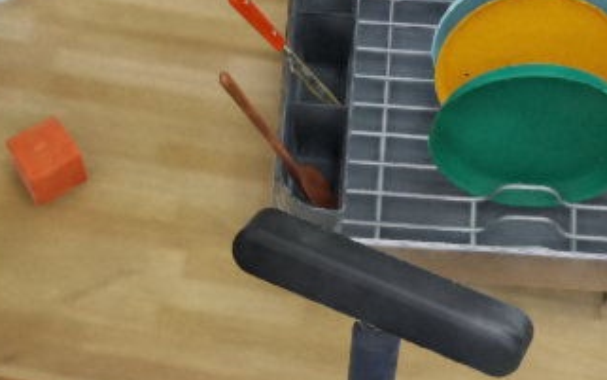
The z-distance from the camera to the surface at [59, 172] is 1.42 m.
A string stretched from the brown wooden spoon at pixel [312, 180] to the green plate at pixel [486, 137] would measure 0.16 m.
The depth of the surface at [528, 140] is 1.35 m.
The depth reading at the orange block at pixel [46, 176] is 1.41 m.
